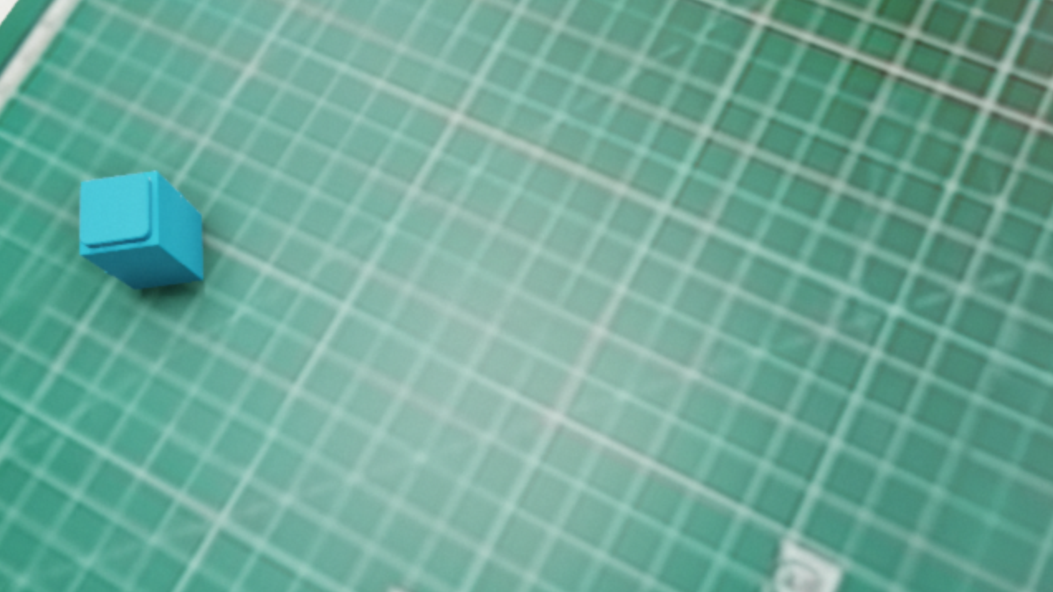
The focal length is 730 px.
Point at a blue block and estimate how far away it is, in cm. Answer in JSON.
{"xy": [114, 220], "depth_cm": 13.8}
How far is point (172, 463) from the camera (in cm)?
15.0
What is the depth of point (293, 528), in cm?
14.5
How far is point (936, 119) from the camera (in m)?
0.15
